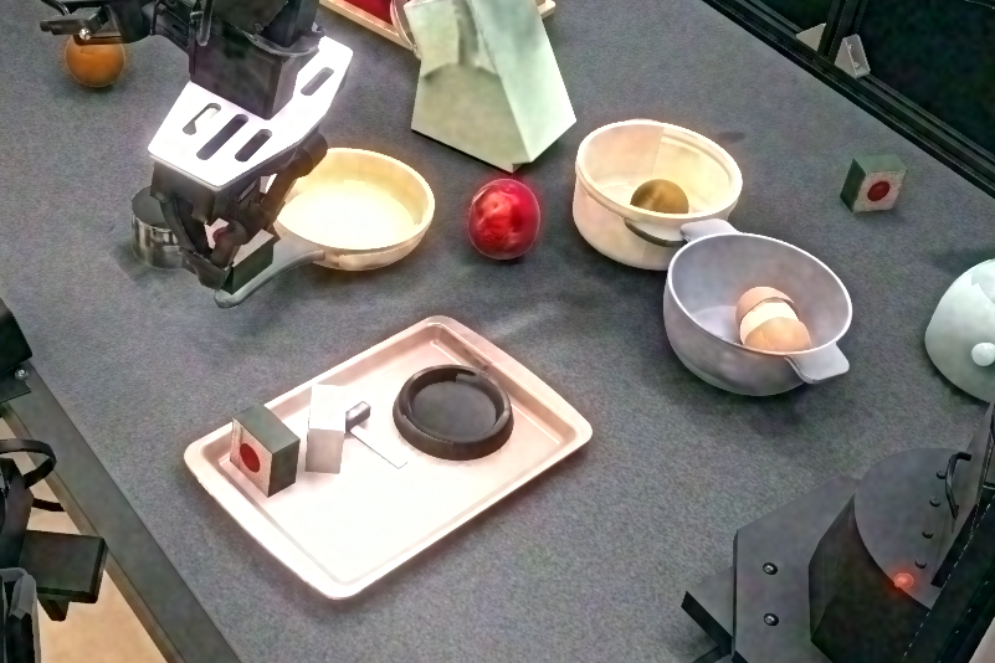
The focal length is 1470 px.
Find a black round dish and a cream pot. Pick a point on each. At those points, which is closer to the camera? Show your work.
Black round dish: at (451, 401), depth ≈ 90.9 cm
Cream pot: at (601, 200), depth ≈ 100.8 cm
Compare the depths: 90.9 < 100.8
Closer: black round dish
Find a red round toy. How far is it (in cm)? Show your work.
Pixel: (507, 229)
Edges: (503, 179), (503, 259)
Apparent size = 259 − 179 = 80 px
Actual size ≈ 5.5 cm
Distance = focal length × actual size ÷ apparent size = 1470 × 5.5 ÷ 80 = 101.1 cm
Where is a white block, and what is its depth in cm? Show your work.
Pixel: (332, 415)
Edges: (322, 472), (330, 384)
Apparent size = √((330 − 322)² + (472 − 384)²) = 88 px
Actual size ≈ 5.1 cm
Distance = focal length × actual size ÷ apparent size = 1470 × 5.1 ÷ 88 = 85.2 cm
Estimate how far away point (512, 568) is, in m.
0.829
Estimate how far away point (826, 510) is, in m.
0.836
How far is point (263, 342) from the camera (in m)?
0.944
